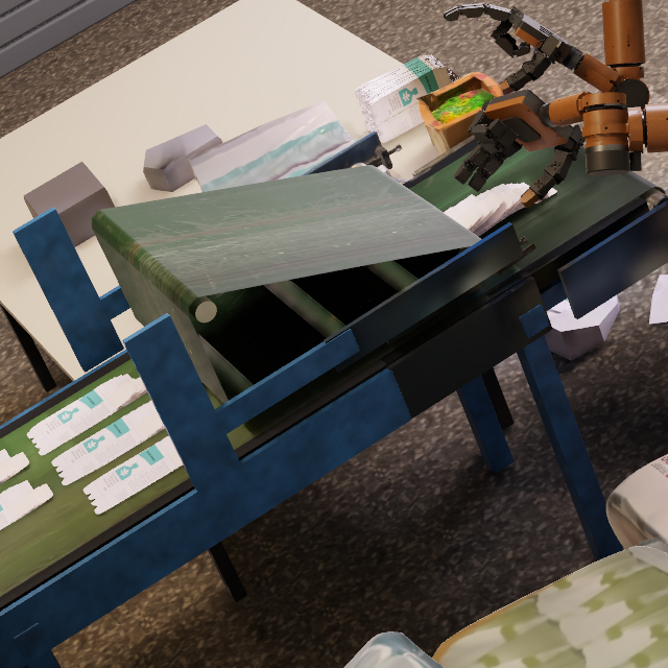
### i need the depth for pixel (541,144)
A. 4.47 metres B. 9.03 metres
A. 4.47 metres

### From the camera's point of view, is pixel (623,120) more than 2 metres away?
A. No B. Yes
B. Yes

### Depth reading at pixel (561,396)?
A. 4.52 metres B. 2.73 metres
A. 4.52 metres

